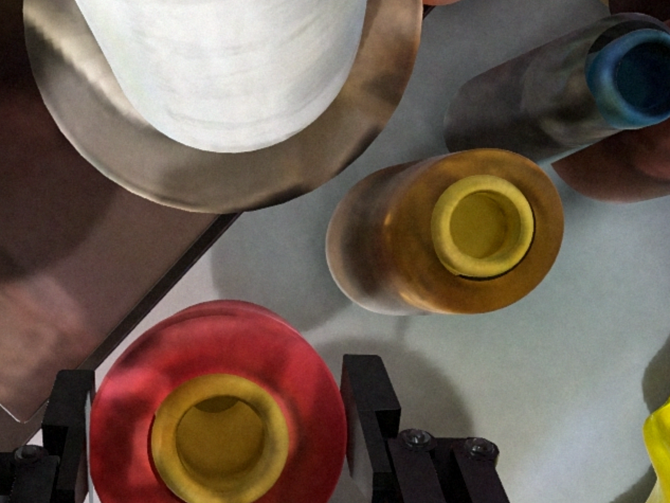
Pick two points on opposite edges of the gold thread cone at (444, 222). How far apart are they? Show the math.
Real size ≈ 3.9 cm
Edge pixels: (443, 154), (446, 314)
Apparent size = √((446 − 443)² + (314 − 154)²) = 160 px
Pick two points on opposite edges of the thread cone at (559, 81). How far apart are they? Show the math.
Real size ≈ 3.0 cm
Edge pixels: (545, 43), (585, 147)
Apparent size = √((585 − 545)² + (147 − 43)²) = 111 px
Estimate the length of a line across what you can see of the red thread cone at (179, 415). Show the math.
Real size ≈ 4.6 cm
Edge pixels: (90, 416), (345, 415)
Apparent size = √((345 − 90)² + (416 − 415)²) = 255 px
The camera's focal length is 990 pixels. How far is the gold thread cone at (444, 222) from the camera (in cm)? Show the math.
Distance = focal length × real size / apparent size = 990 × 3.9 / 160 = 24.1 cm
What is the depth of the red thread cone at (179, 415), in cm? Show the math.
Distance = focal length × real size / apparent size = 990 × 4.6 / 255 = 17.9 cm
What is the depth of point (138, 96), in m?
0.22
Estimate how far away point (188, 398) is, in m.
0.17
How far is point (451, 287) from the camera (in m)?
0.24
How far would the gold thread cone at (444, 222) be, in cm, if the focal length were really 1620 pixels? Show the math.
Distance = focal length × real size / apparent size = 1620 × 3.9 / 160 = 39.5 cm
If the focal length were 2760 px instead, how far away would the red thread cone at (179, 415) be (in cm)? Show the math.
Distance = focal length × real size / apparent size = 2760 × 4.6 / 255 = 49.8 cm
